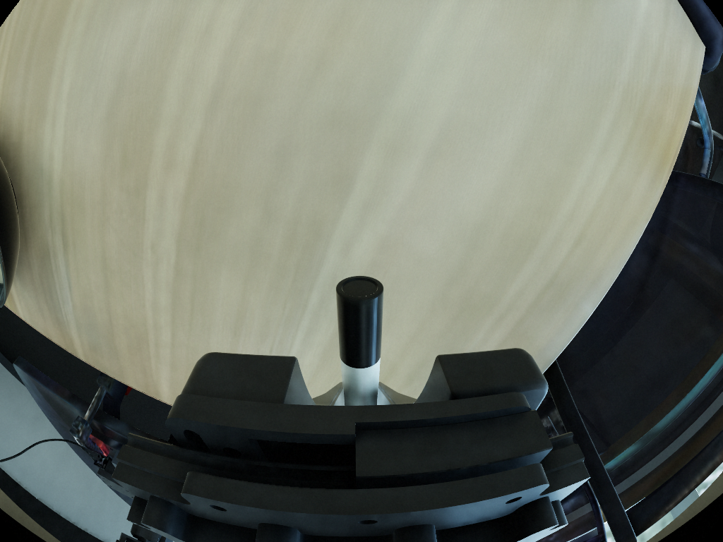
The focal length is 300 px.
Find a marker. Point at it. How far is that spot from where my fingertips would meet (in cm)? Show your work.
Where the fingertips would meet: at (358, 388), depth ≈ 15.6 cm
Marker: at (356, 394), depth ≈ 13.1 cm
Forward = object depth - fingertip depth = 13.1 - 15.6 = -2.5 cm
Right of the fingertips ≈ -0.1 cm
Down from the fingertips ≈ -0.7 cm
Distance = √(forward² + right² + down²) = √((-2.5)² + (-0.1)² + (-0.7)²) = 2.6 cm
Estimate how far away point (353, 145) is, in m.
0.16
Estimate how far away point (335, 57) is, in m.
0.14
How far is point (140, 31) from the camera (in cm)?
11.1
